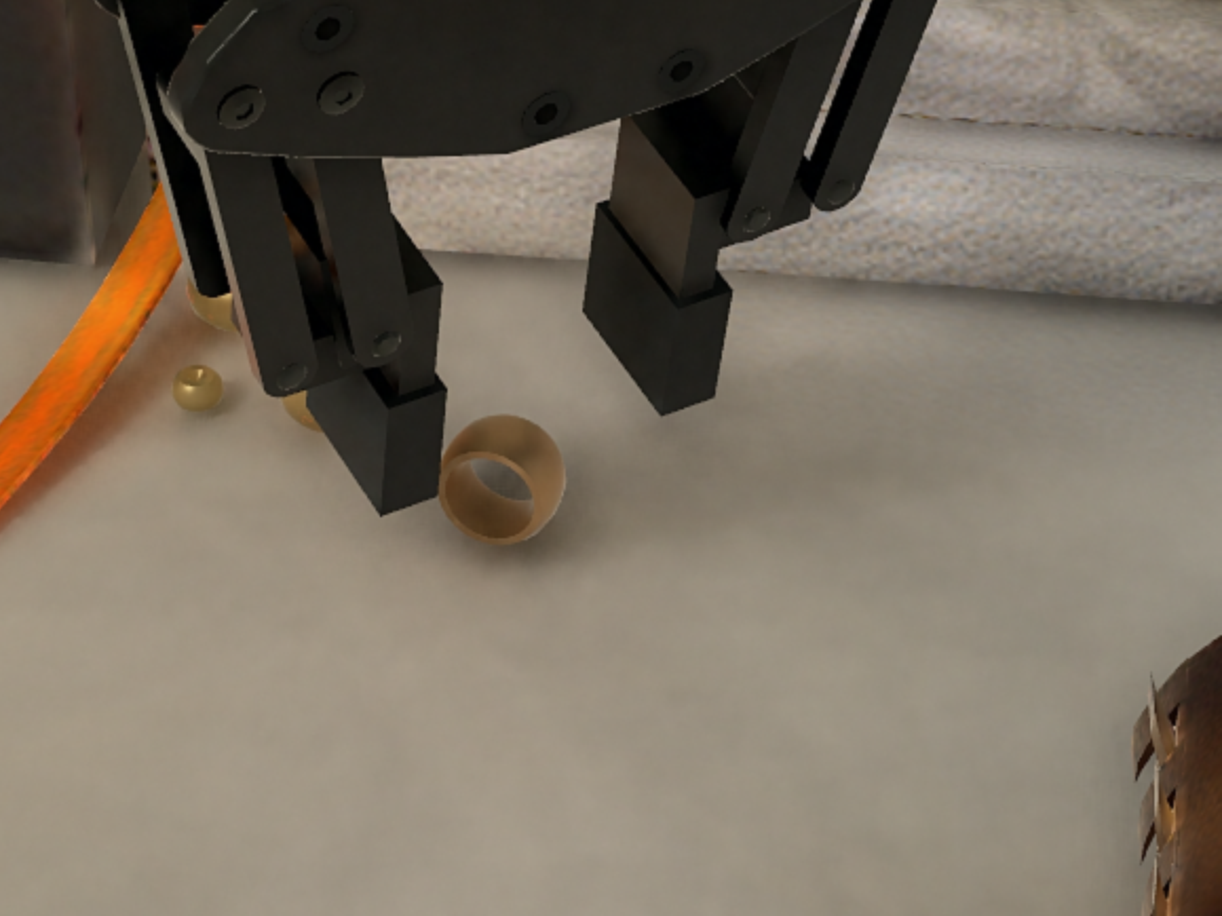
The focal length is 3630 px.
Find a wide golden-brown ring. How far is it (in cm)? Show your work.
Pixel: (473, 440)
Edges: (502, 413), (502, 544)
Span in the image = 544 - 413 = 131 px
True span ≈ 1.4 cm
Depth = focal length × true span / span in the image = 3630 × 1.4 / 131 = 38.8 cm
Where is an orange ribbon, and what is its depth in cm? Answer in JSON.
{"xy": [159, 245], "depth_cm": 42.6}
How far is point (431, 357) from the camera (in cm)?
37.1
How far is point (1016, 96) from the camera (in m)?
0.429
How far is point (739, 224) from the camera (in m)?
0.378
